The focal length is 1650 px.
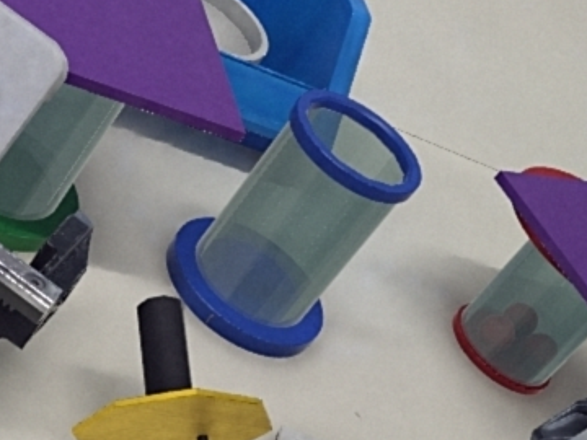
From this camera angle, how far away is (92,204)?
2.160 feet

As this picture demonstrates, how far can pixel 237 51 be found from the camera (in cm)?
76.4

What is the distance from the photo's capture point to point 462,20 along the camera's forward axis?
102.5 cm

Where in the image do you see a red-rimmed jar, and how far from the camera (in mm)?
[530, 344], 724 mm

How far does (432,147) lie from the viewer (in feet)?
2.862

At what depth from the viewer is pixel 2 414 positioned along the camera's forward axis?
21.24 inches

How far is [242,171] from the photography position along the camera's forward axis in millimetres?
744

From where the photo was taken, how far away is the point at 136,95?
0.551 meters

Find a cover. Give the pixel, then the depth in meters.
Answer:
(118,15), 0.584 meters

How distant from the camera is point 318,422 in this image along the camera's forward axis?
638mm

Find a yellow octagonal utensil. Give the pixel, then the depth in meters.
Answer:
(168, 432), 0.535 meters
